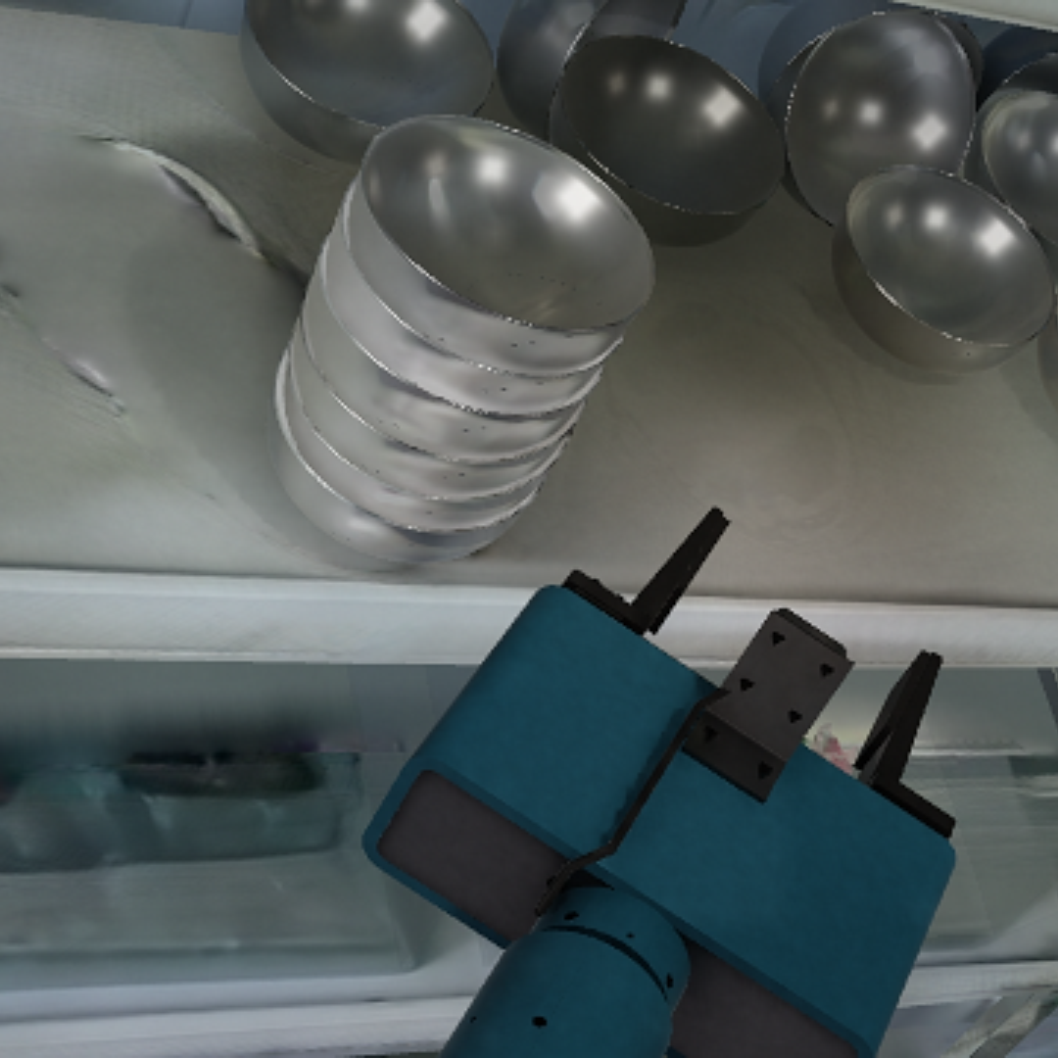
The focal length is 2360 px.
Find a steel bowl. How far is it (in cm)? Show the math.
Pixel: (997, 289)
Endpoints: (853, 188), (1018, 352)
Size in pixels = sqrt((1018 - 853)^2 + (352 - 188)^2) = 233 px
Actual size: about 11.7 cm
Depth = focal length * actual size / size in pixels = 2360 * 11.7 / 233 = 118.5 cm
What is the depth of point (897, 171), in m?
1.185
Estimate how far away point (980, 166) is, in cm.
122.1
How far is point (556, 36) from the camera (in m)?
1.069
